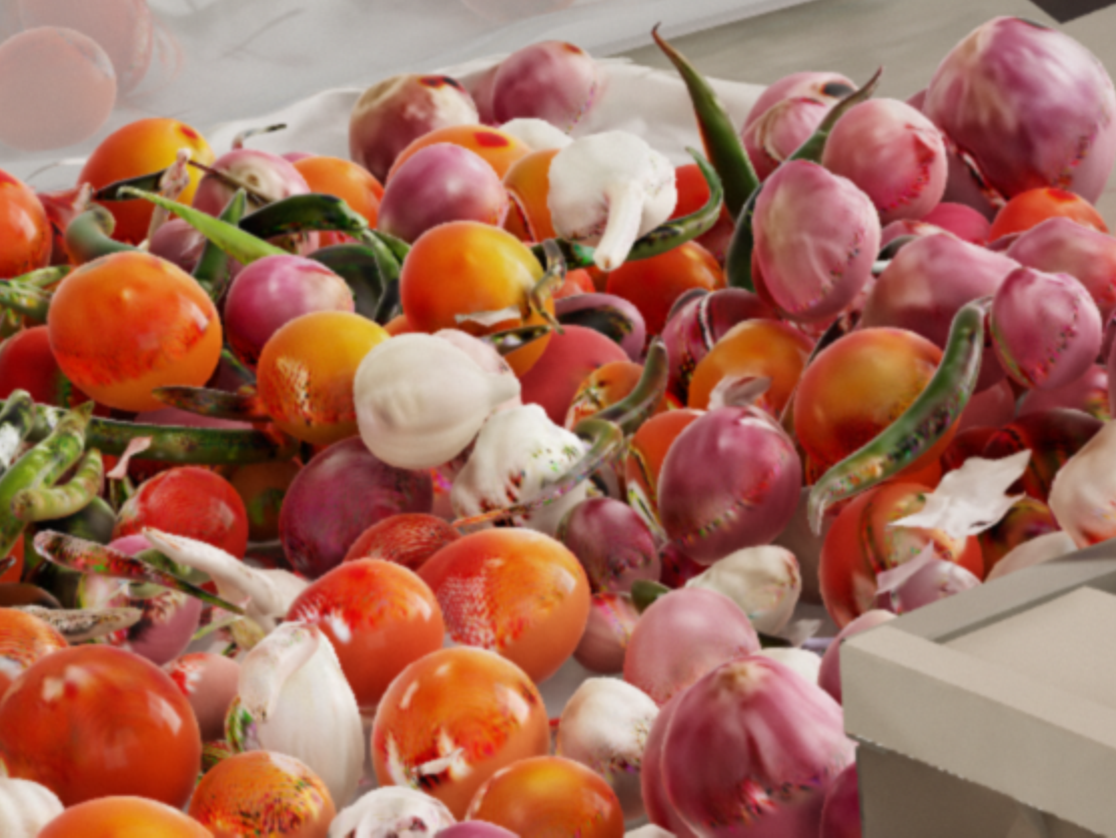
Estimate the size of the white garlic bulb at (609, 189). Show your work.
Actual size ≈ 3.7 cm
Edges: (568, 242), (646, 142)
Size in pixels = sqrt((646 - 568)^2 + (242 - 142)^2) = 127 px
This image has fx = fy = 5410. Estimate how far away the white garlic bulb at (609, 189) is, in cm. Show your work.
Distance from the camera = focal length * actual size / size in pixels = 5410 * 3.7 / 127 = 157.6 cm
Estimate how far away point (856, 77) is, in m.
1.904
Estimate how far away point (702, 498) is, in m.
1.439
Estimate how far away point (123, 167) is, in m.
1.761
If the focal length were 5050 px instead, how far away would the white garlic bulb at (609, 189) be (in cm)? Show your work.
Distance from the camera = focal length * actual size / size in pixels = 5050 * 3.7 / 127 = 147.1 cm
